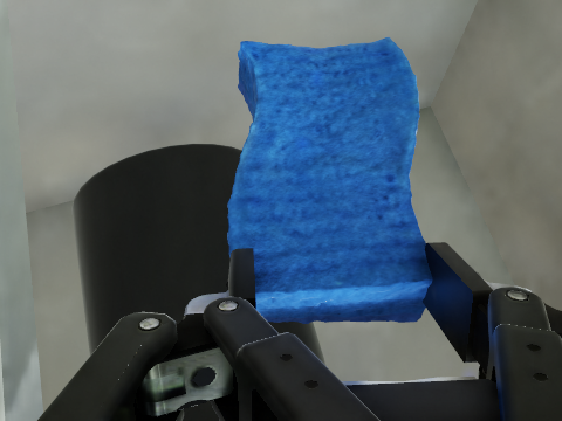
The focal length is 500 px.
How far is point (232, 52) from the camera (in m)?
0.582
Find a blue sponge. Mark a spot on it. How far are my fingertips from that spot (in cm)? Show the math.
Where the fingertips would meet: at (335, 267), depth ≈ 17.1 cm
Blue sponge: at (338, 107), depth ≈ 19.7 cm
Ahead = object depth − fingertip depth = 19.7 − 17.1 = 2.6 cm
Right of the fingertips ≈ 0.5 cm
Down from the fingertips ≈ -6.0 cm
Total distance = √(ahead² + right² + down²) = √(2.6² + 0.5² + (-6.0)²) = 6.6 cm
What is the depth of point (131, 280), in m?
0.330
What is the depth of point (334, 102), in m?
0.199
